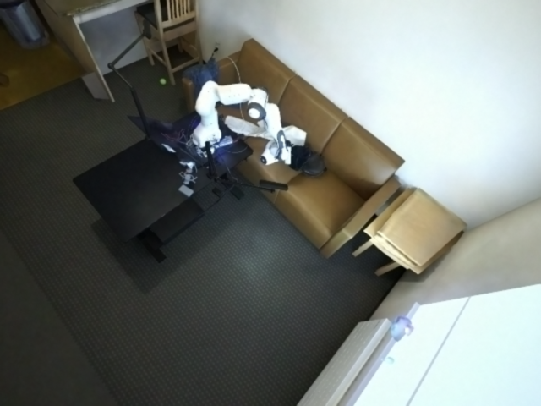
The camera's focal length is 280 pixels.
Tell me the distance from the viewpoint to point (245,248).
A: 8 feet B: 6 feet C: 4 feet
A
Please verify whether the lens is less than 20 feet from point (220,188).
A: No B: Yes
B
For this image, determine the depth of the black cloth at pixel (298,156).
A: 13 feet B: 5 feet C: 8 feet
C
